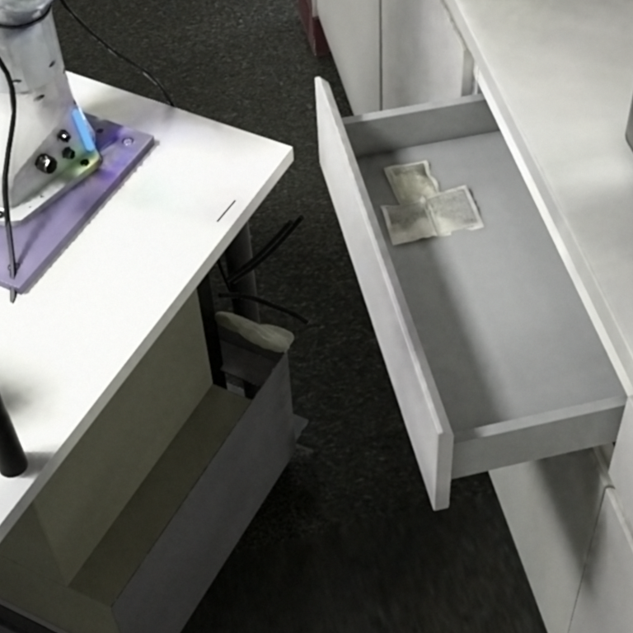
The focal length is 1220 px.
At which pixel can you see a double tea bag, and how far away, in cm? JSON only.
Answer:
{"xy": [420, 225], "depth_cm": 163.0}

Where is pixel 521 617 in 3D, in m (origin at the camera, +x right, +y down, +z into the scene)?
(0.342, 0.503, 2.032)

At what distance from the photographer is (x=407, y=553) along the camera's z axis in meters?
2.12

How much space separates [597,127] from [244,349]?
0.74 meters

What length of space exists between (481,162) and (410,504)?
2.385 feet

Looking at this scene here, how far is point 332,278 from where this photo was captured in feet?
8.28

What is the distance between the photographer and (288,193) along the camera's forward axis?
105.68 inches

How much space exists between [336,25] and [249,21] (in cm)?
50.6

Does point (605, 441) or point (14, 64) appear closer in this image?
point (605, 441)

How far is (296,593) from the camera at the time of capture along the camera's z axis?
6.829 feet

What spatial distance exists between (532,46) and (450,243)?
279mm

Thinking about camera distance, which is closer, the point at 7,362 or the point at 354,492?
the point at 7,362

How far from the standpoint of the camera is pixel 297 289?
250.8cm

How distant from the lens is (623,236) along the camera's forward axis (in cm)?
135.4

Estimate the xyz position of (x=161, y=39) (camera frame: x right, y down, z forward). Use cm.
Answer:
(-38.3, -68.7, 304.1)

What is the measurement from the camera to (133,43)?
3.04 meters

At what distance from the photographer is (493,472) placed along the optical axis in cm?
203.0

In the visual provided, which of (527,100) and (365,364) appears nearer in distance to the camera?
(527,100)
